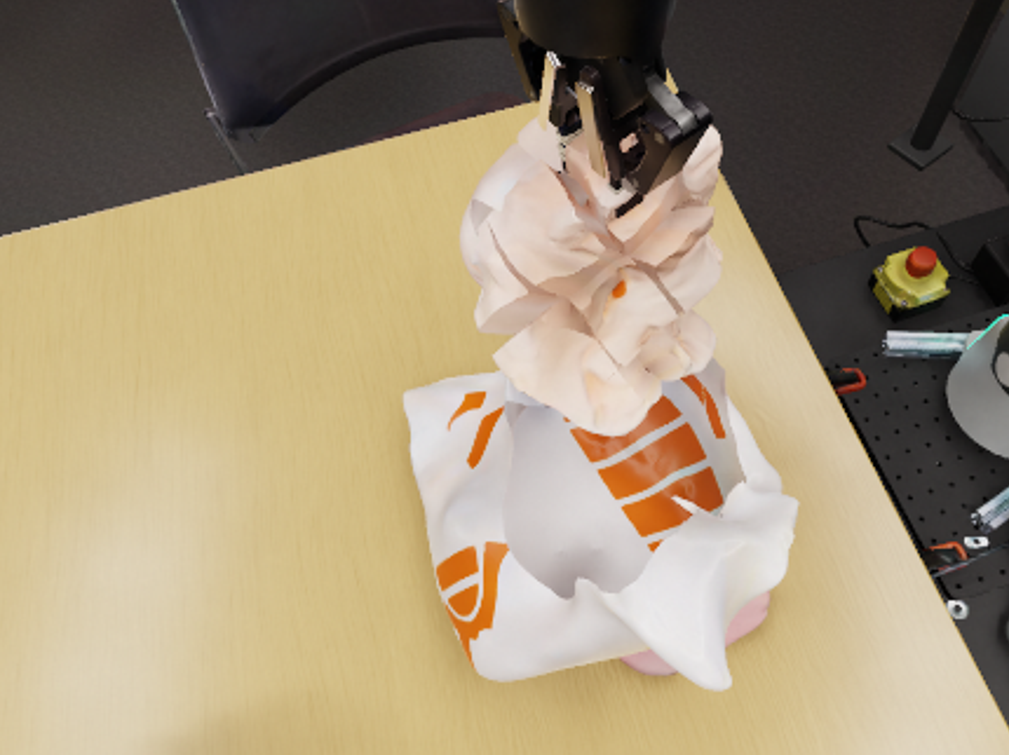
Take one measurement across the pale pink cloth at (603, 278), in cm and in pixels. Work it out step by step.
True span ≈ 16.1 cm
Endpoints: (469, 271), (715, 284)
Apparent span = √((715 − 469)² + (284 − 271)²) = 246 px
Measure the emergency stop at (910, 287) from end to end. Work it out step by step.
True span ≈ 8.2 cm
Endpoints: (898, 253), (920, 313)
Apparent span = √((920 − 898)² + (313 − 253)²) = 64 px
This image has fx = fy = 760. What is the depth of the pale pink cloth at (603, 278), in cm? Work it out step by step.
Distance = focal length × true span ÷ apparent span = 760 × 16.1 ÷ 246 = 49.7 cm
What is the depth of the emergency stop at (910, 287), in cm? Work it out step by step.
Distance = focal length × true span ÷ apparent span = 760 × 8.2 ÷ 64 = 97.4 cm
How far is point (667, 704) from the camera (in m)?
0.661
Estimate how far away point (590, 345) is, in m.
0.489
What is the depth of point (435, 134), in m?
1.016
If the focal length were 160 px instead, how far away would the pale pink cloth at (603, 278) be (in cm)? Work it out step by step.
Distance = focal length × true span ÷ apparent span = 160 × 16.1 ÷ 246 = 10.5 cm
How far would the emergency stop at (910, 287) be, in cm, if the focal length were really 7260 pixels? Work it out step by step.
Distance = focal length × true span ÷ apparent span = 7260 × 8.2 ÷ 64 = 930.2 cm
